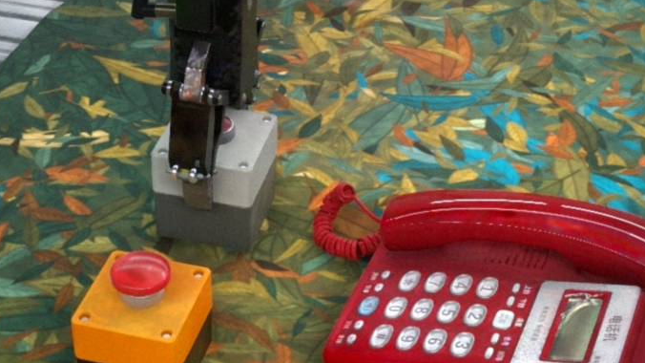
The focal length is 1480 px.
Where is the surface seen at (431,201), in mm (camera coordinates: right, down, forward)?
(77, 14, 1040)

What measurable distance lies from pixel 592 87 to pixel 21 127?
49.1cm

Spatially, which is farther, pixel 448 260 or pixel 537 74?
pixel 537 74

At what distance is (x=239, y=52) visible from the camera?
3.332 feet

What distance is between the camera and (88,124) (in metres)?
1.230

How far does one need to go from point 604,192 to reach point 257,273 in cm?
29.0

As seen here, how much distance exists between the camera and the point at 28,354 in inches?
39.78

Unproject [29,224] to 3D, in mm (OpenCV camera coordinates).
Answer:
(-224, 33, 1124)

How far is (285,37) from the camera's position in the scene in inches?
52.97

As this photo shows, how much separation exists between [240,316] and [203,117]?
5.67 inches

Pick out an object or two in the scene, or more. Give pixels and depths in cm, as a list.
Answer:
- red coiled phone cord (343, 188): 110.3 cm
- red telephone handset (620, 252): 98.1 cm
- orange box (130, 335): 93.5 cm

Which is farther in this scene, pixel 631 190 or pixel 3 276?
pixel 631 190

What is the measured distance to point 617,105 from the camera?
1265mm

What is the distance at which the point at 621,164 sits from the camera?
3.927 feet

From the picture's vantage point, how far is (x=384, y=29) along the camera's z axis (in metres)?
1.358

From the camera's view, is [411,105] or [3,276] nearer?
[3,276]

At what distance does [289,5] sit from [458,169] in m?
0.289

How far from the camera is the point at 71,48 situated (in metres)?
1.327
